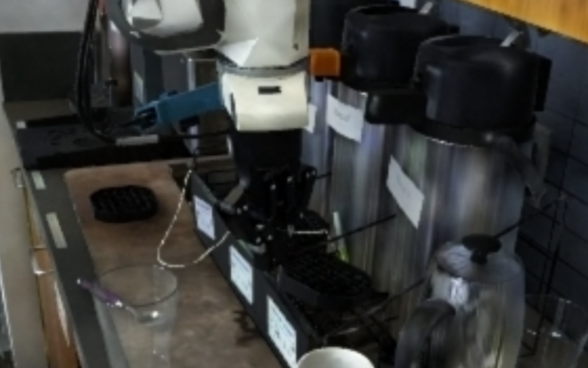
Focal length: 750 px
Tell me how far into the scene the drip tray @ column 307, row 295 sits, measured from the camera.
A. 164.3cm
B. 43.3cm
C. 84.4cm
C
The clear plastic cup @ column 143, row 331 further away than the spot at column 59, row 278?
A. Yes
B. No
B
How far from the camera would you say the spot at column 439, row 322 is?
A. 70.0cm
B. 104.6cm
A
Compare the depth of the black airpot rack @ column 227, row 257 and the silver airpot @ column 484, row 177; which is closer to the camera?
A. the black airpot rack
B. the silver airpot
B
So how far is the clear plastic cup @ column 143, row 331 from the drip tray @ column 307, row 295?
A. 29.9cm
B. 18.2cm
B
